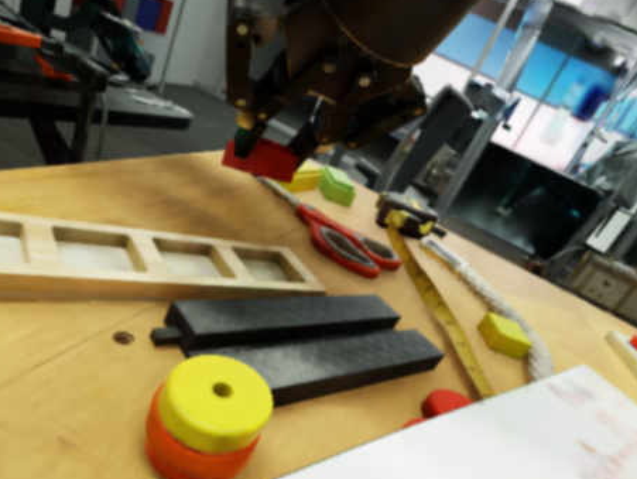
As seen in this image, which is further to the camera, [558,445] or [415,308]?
[415,308]

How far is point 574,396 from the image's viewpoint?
0.950 feet

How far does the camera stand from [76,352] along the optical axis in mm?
182

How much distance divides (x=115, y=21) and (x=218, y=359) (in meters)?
0.61

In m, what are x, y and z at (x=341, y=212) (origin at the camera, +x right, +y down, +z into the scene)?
(0.024, -0.028, 0.516)

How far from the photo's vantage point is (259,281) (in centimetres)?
27.0

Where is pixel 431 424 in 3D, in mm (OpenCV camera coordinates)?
(48, 79, 199)

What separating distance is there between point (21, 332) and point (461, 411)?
7.51 inches

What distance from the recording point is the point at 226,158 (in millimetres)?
366

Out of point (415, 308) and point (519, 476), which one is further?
point (415, 308)

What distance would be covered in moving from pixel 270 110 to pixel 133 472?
0.22m

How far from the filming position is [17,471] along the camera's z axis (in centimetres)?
13.2

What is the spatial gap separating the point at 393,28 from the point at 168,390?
185mm

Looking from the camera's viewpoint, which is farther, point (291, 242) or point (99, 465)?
point (291, 242)

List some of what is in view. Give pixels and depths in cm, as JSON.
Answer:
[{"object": "red block", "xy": [264, 154], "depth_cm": 32.3}, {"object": "yellow disc", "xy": [192, 406], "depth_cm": 14.4}]

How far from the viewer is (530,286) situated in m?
0.57

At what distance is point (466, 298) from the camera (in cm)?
43.6

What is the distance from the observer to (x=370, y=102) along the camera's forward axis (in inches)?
12.90
